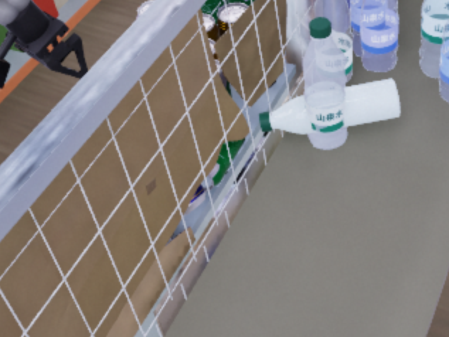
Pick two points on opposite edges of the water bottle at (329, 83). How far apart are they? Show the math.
Actual size ≈ 6.0 cm
Endpoints: (304, 83), (345, 83)
Size in the image = 345 − 304 = 41 px
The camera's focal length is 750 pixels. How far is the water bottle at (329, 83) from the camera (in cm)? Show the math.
Distance = focal length × actual size / size in the image = 750 × 6.0 / 41 = 109.8 cm
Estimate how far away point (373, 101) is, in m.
1.142
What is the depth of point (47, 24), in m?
1.136
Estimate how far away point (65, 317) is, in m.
0.847
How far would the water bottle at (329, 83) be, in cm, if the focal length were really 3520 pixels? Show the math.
Distance = focal length × actual size / size in the image = 3520 × 6.0 / 41 = 515.1 cm
